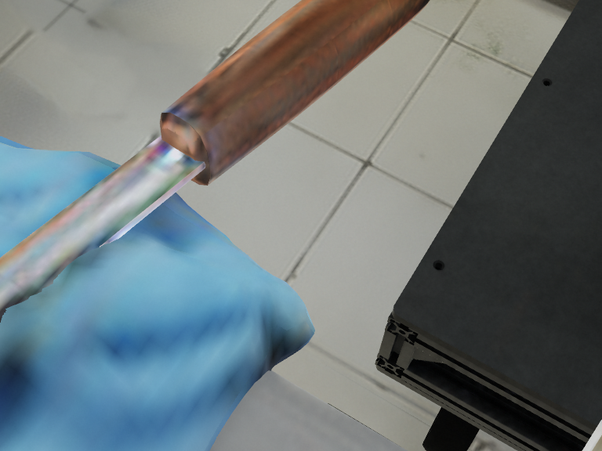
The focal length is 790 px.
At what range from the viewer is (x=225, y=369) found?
0.215 metres

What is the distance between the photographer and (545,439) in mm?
696

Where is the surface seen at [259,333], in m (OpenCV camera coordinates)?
(-0.012, 0.031, 0.224)

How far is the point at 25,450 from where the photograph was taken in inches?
7.69

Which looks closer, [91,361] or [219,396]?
[91,361]

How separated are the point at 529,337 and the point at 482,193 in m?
0.140

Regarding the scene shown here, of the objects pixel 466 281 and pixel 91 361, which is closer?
pixel 91 361

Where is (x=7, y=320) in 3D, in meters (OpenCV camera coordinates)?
(-0.076, 0.025, 0.205)

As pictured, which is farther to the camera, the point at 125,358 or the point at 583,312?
the point at 583,312

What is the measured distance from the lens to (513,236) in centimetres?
69.1

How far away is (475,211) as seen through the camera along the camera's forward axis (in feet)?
2.307

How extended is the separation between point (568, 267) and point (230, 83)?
50.4 cm

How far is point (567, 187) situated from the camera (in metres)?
0.718

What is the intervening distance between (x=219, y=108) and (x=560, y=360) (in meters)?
0.478

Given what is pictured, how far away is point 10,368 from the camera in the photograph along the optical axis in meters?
0.197

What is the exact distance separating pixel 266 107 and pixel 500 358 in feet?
1.454

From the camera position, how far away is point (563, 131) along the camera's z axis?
2.459 feet

